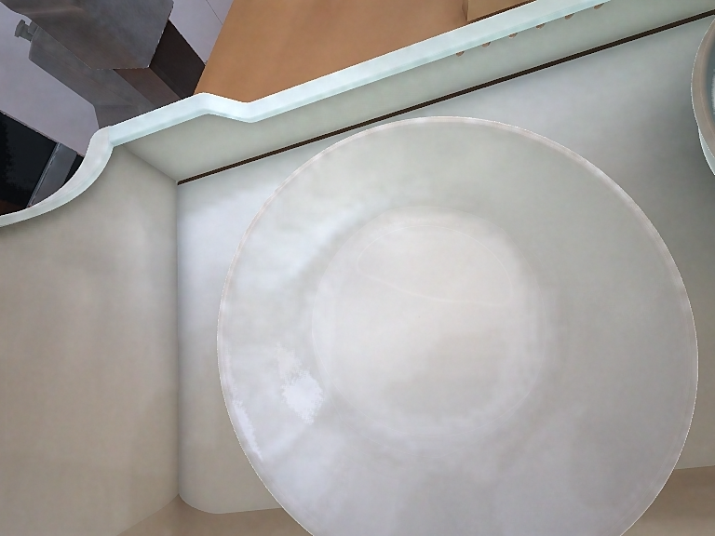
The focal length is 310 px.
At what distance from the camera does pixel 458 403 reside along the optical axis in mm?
115

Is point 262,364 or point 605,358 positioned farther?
point 262,364

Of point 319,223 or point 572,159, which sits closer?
point 572,159

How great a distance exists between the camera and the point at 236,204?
0.246m

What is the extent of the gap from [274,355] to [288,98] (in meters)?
0.161

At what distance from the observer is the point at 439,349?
0.121 metres

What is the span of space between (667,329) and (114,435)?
0.248 m

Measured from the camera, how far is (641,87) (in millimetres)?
195

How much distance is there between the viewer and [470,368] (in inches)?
4.62

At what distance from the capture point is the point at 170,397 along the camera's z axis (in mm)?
211

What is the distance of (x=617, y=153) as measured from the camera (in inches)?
7.42

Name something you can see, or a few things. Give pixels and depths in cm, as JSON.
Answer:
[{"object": "deep dish", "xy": [446, 273], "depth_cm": 12.8}]

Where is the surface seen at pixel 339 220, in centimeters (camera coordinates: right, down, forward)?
(-0.8, -2.2, 13.9)

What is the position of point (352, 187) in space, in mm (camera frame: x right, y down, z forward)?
(-2, -35, 135)

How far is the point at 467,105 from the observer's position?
0.220 m

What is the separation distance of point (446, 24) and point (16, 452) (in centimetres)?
36.7

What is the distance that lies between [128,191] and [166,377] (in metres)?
0.132

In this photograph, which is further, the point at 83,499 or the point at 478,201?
the point at 83,499
